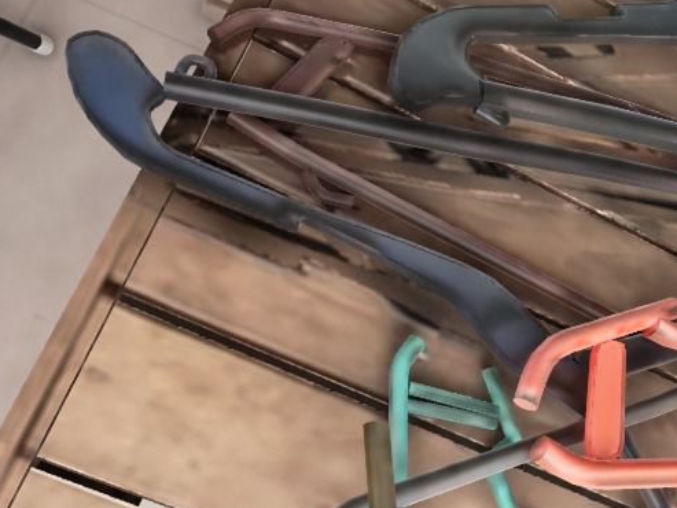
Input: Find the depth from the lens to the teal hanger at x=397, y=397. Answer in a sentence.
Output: The distance between the lens and the teal hanger at x=397, y=397 is 8.8 in.
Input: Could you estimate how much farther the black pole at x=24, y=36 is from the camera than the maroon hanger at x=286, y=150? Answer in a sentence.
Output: Compared with the maroon hanger at x=286, y=150, the black pole at x=24, y=36 is farther from the lens by 12.6 in.
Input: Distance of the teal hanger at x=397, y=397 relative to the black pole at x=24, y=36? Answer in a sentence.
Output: The Euclidean distance from the black pole at x=24, y=36 to the teal hanger at x=397, y=397 measures 18.4 in.
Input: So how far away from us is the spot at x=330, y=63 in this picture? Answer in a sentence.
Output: The distance from the camera to the spot at x=330, y=63 comes out to 10.0 in.
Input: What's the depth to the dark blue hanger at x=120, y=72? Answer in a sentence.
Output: The distance from the camera to the dark blue hanger at x=120, y=72 comes out to 8.8 in.
